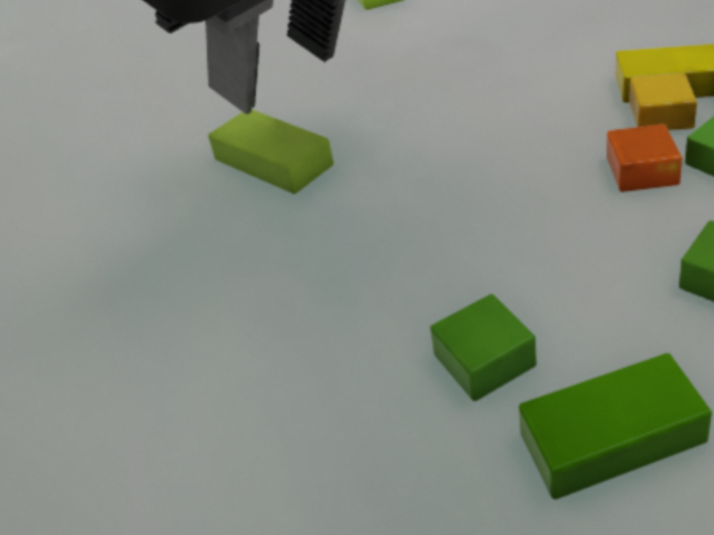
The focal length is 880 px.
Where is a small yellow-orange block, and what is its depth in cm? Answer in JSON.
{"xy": [676, 111], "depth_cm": 43.5}
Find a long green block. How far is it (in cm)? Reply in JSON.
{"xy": [637, 423], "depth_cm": 28.4}
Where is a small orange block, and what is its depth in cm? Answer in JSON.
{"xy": [637, 160], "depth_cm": 39.8}
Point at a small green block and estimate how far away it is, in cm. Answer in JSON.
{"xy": [713, 155], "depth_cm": 40.4}
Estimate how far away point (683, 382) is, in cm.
29.6
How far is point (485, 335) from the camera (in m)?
0.319
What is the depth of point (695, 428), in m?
0.288
